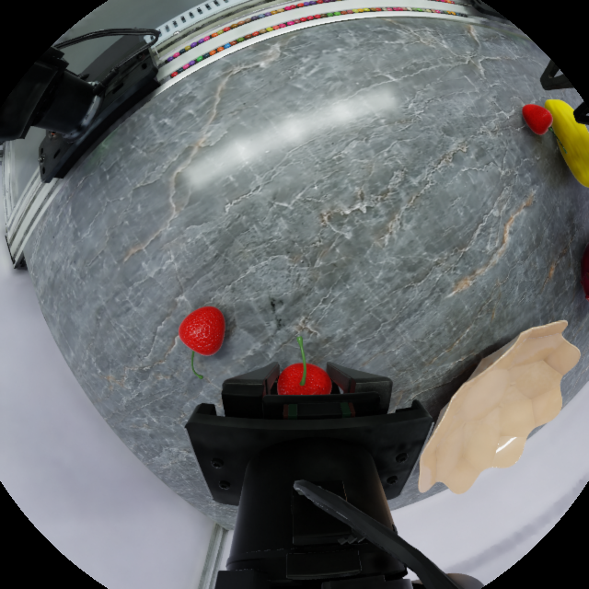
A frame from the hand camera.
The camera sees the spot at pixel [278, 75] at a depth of 15 centimetres.
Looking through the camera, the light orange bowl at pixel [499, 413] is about 22 centimetres away.
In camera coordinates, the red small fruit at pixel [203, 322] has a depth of 18 centimetres.
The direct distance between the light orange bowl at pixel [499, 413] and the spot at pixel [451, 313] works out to 20 centimetres.
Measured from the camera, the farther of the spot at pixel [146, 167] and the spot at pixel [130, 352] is the spot at pixel [130, 352].
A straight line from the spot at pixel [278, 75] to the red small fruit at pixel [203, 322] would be 23 centimetres long.
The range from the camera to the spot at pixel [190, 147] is 17 centimetres.
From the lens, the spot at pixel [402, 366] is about 21 centimetres away.
